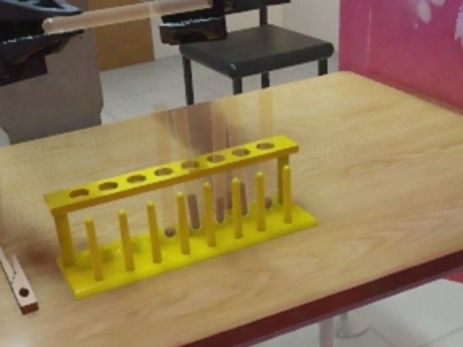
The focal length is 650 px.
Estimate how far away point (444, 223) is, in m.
0.760
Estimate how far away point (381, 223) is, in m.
0.770
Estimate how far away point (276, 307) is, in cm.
64.3
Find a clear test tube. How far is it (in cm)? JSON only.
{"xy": [75, 23], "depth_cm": 57.4}
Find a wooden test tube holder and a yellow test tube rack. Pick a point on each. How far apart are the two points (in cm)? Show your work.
Wooden test tube holder: at (21, 289), depth ≈ 68.5 cm
Yellow test tube rack: at (108, 270), depth ≈ 70.9 cm
Offset across the image ≈ 8.9 cm
Depth offset = 70.9 - 68.5 = 2.4 cm
Straight-line distance = √(offset across the image² + depth offset²) = √(8.9² + 2.4²) = 9.2 cm
